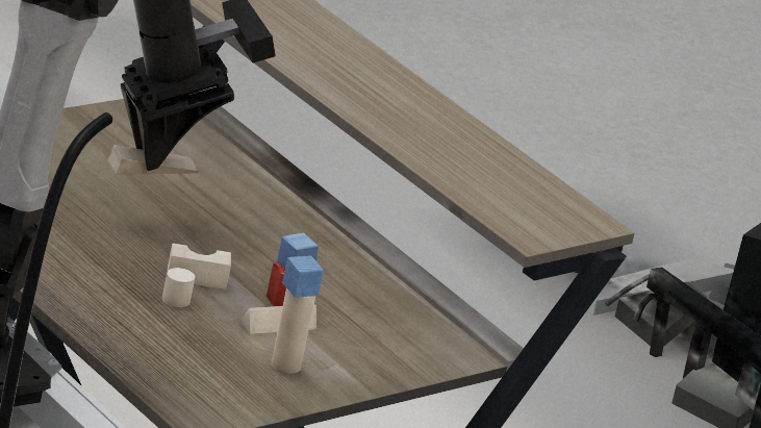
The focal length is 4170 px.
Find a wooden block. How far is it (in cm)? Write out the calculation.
Pixel: (211, 276)
Opposite edges: (168, 261), (229, 271)
Size in pixels = √((229 − 168)² + (271 − 261)²) = 62 px
True size ≈ 6.3 cm
Depth = focal length × true size ÷ size in pixels = 4170 × 6.3 ÷ 62 = 423.7 cm
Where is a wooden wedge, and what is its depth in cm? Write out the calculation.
Pixel: (129, 158)
Opposite edges: (108, 158), (195, 172)
Size in pixels = √((195 − 108)² + (172 − 158)²) = 88 px
True size ≈ 9.2 cm
Depth = focal length × true size ÷ size in pixels = 4170 × 9.2 ÷ 88 = 436.0 cm
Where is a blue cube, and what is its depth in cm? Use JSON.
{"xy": [307, 280], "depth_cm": 409.9}
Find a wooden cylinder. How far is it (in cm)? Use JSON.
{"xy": [181, 292], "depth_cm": 421.4}
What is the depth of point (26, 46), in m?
3.963
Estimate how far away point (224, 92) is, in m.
4.297
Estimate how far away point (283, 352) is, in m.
4.136
